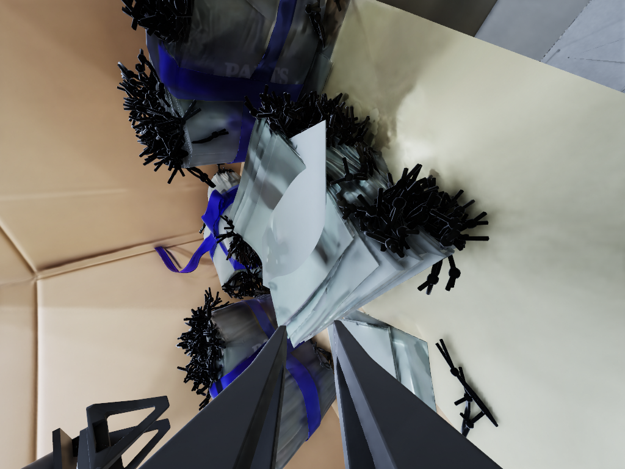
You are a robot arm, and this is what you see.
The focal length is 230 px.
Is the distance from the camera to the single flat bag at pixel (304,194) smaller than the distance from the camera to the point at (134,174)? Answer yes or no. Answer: yes
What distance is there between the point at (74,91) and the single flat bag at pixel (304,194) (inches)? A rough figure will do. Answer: about 16 inches
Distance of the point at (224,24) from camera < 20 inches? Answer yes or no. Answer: yes
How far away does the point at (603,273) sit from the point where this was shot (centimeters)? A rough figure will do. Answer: about 17 centimeters
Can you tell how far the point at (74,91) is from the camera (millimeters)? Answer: about 344 millimeters
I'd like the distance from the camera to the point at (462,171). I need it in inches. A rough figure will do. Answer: about 9 inches
